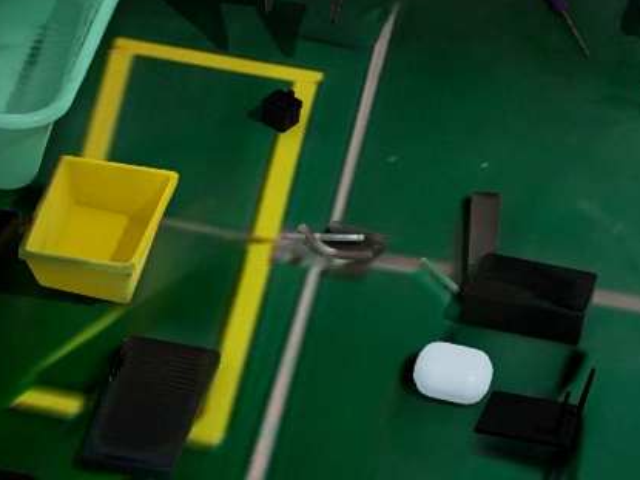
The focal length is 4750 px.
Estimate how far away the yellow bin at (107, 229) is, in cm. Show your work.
Actual size ~ 10.8 cm
Edges: (38, 201), (151, 245)
Size in the image = sqrt((151 - 38)**2 + (245 - 201)**2) = 121 px
Distance from the camera = focal length * actual size / size in the image = 4750 * 10.8 / 121 = 424.0 cm
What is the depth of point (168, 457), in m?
3.858
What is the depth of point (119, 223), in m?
4.125
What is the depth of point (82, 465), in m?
3.851
